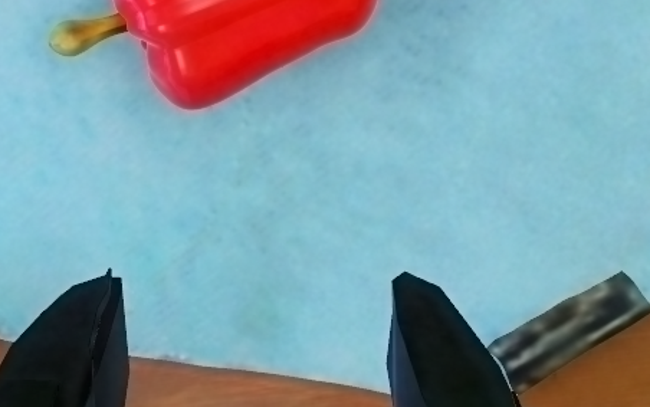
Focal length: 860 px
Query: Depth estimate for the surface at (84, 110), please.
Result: 23.1 cm
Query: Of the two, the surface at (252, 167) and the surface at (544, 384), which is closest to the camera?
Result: the surface at (252, 167)
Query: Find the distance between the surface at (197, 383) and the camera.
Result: 27.5 cm
